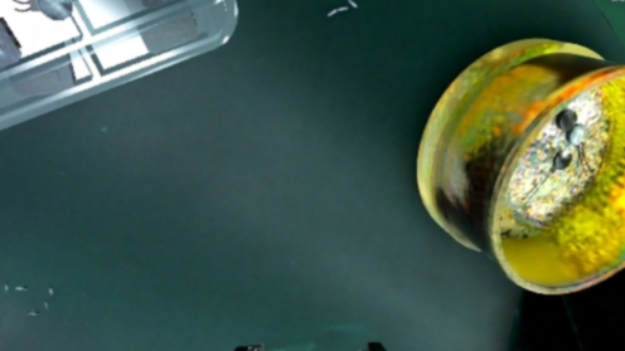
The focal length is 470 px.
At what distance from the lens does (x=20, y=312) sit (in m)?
0.159

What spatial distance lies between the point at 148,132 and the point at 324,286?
93 mm

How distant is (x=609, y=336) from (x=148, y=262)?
17.2cm

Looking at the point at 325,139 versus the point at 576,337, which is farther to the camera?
the point at 576,337

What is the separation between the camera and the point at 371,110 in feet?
0.555

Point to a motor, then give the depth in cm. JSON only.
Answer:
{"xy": [558, 161], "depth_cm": 18.0}

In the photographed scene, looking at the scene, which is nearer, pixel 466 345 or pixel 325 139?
pixel 325 139

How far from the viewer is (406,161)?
0.182 m

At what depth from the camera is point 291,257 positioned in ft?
0.602

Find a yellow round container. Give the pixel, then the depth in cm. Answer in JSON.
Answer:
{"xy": [466, 123], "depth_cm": 16.1}

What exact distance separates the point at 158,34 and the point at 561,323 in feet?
0.630

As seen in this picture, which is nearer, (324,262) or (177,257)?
(177,257)

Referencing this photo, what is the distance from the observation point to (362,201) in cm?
18.3

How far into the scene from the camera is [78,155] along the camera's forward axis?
145 millimetres

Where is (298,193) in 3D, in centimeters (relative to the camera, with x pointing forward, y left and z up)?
(17.3, 0.5, -0.6)

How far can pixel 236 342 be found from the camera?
0.192 metres

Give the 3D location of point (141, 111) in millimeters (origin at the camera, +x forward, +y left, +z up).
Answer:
(146, 53, 20)

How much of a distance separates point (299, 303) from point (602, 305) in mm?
119

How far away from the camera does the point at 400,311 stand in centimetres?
21.2
